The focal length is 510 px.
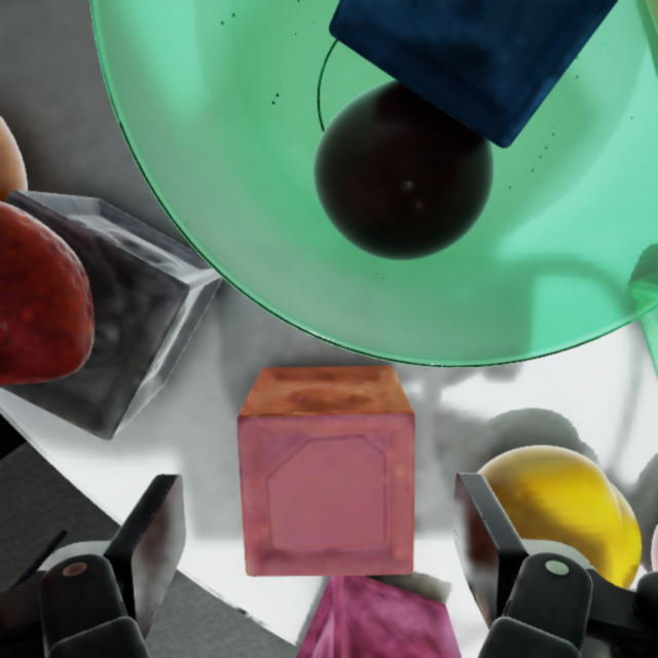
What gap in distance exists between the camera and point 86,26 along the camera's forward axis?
177 mm

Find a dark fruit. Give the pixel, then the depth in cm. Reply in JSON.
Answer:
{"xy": [386, 150], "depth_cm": 13.4}

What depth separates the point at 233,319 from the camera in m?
0.198

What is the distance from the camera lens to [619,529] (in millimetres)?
165

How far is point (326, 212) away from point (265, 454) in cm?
7.7

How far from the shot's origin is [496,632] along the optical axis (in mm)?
73

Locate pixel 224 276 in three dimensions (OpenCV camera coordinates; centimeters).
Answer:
(-2.2, -1.1, 10.9)

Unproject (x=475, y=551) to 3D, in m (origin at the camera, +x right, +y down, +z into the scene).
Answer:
(0.033, 0.050, 0.114)

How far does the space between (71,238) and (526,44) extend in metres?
0.125

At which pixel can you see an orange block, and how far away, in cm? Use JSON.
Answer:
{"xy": [349, 441], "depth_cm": 15.4}

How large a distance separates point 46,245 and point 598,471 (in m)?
0.182

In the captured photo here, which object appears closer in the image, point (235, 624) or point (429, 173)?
point (429, 173)

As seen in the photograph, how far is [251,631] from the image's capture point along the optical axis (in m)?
1.086

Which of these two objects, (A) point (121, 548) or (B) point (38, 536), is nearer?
(A) point (121, 548)

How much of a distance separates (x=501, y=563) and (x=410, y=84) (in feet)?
0.364

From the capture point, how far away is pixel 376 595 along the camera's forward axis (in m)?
0.212

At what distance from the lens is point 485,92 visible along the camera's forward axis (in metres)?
0.124

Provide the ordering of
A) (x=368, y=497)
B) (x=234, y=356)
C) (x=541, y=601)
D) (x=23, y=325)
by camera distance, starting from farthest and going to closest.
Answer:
(x=234, y=356) → (x=368, y=497) → (x=23, y=325) → (x=541, y=601)

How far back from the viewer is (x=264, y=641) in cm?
109.0
